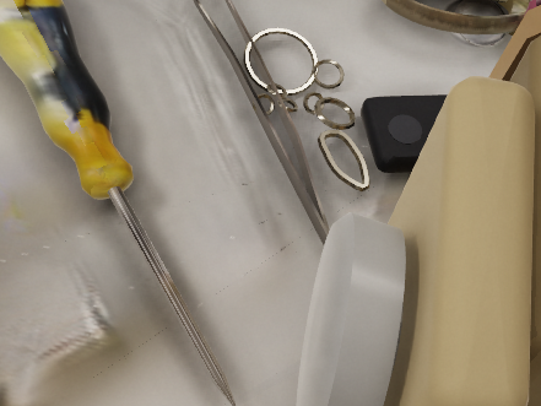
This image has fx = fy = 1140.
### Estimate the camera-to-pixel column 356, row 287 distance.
about 10.9 inches

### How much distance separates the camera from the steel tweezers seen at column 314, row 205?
about 16.1 inches

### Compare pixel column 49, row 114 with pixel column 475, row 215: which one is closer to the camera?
pixel column 475, row 215

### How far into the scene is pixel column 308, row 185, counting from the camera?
about 16.2 inches

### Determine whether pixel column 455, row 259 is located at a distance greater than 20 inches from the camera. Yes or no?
no

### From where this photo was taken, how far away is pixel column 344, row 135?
about 16.6 inches

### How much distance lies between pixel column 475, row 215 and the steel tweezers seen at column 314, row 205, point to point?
about 5.6 inches

